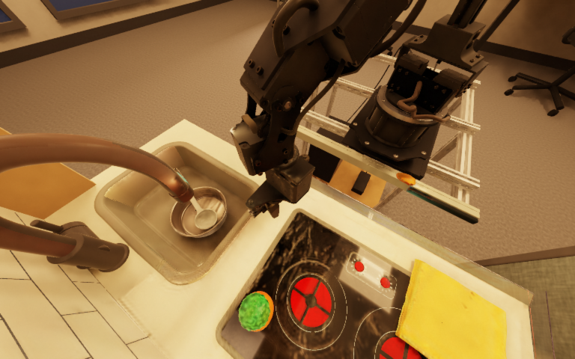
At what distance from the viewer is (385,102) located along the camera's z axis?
288 mm

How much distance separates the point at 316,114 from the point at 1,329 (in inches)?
18.91

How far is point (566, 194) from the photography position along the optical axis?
110.4 cm

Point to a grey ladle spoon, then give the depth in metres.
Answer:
[202,218], 0.326 metres

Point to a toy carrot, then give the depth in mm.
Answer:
[254,309], 173 mm

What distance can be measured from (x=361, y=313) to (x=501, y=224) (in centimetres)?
135.4

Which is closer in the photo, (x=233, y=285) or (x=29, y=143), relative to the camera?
(x=29, y=143)

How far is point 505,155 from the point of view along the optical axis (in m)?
1.272

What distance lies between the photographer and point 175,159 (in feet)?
1.219

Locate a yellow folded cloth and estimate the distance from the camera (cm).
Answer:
(433, 310), 20.9 cm

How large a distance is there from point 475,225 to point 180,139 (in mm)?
1456

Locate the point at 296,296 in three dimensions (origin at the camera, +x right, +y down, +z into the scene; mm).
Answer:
(12, 149, 220)

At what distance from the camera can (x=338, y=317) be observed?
210 millimetres

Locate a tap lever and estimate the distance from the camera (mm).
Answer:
[46,226], 192 mm

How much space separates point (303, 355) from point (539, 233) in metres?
1.577

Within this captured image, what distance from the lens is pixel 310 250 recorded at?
0.251 meters

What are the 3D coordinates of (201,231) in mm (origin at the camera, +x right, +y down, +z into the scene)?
(-161, 97, 321)

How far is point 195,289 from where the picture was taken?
22.3cm

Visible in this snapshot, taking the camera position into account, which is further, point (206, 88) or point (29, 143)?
point (206, 88)

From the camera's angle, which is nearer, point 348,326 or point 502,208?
point 348,326

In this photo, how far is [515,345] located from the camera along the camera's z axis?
206 mm
